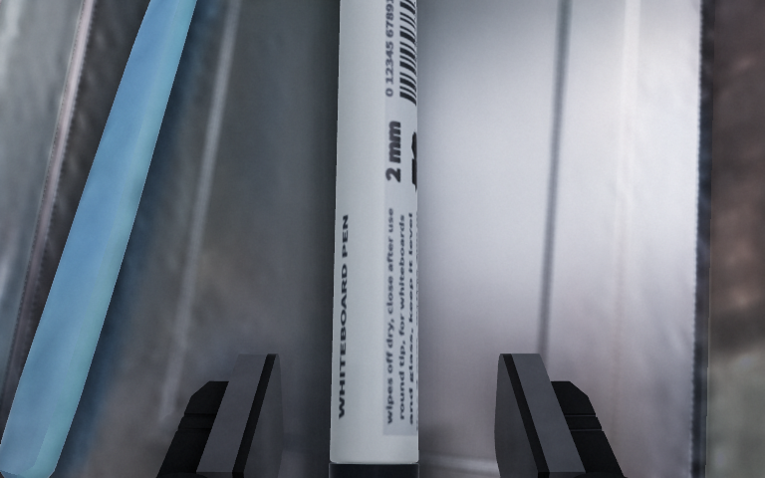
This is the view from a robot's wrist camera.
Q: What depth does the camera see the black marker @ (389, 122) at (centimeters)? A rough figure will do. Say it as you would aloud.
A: seventeen centimetres
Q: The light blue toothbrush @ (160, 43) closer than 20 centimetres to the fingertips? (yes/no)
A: yes
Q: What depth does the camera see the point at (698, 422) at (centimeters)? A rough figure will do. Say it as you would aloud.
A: seventeen centimetres
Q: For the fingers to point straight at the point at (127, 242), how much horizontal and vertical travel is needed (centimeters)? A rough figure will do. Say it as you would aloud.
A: left: six centimetres, then up: two centimetres
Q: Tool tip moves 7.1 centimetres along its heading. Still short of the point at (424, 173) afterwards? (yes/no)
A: no
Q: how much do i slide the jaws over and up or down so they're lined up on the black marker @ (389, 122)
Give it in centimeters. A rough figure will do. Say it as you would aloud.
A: right: zero centimetres, then up: four centimetres
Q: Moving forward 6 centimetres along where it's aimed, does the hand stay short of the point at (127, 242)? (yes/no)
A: no
